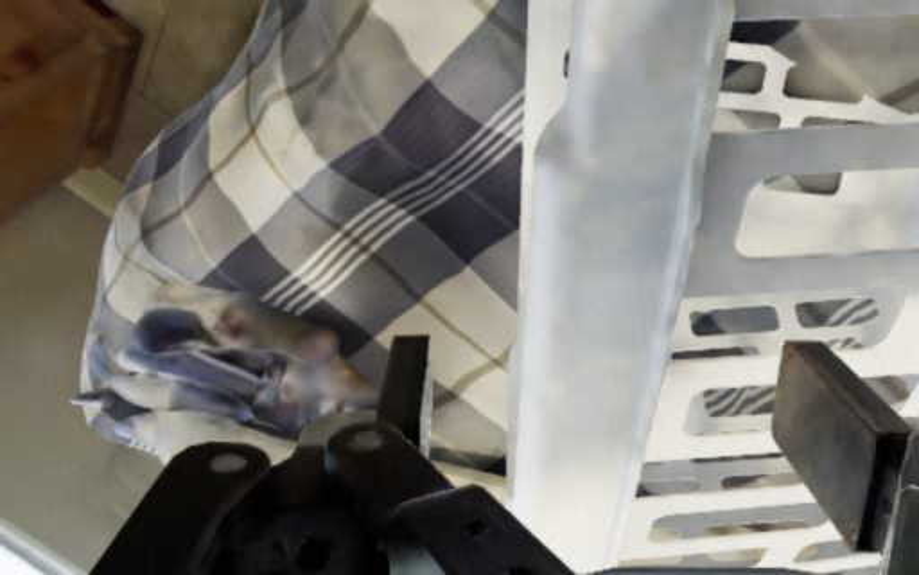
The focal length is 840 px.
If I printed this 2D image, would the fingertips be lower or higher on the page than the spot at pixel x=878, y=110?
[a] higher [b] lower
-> b
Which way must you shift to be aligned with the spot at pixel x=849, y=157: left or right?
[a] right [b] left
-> a
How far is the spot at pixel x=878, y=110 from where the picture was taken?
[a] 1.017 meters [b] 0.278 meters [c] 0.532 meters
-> c
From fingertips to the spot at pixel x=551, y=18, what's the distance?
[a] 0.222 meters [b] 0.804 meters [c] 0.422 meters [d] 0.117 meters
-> c
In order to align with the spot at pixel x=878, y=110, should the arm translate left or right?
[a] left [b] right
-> b
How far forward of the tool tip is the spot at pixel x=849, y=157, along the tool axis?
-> 0.014 meters.
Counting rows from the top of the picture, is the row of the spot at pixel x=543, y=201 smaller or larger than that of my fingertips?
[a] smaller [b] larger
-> a
